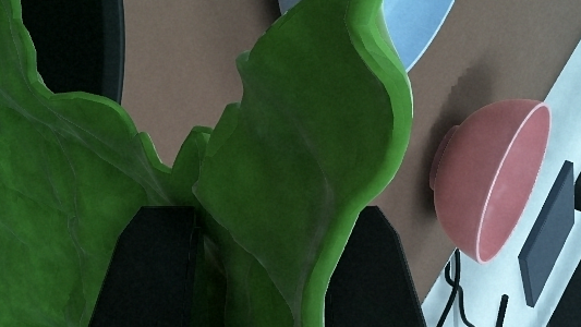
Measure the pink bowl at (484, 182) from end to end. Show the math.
Physical span ≈ 11.7 cm
Edges: (455, 245), (513, 99)
Apparent span = sqrt((513 - 455)^2 + (245 - 99)^2) = 157 px
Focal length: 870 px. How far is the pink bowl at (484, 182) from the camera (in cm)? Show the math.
Distance from the camera = focal length * physical span / apparent span = 870 * 11.7 / 157 = 64.8 cm
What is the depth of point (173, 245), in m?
0.08
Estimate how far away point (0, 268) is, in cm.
14.3
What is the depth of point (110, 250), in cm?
11.3
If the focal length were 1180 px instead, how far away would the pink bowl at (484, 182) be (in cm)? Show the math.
Distance from the camera = focal length * physical span / apparent span = 1180 * 11.7 / 157 = 87.9 cm
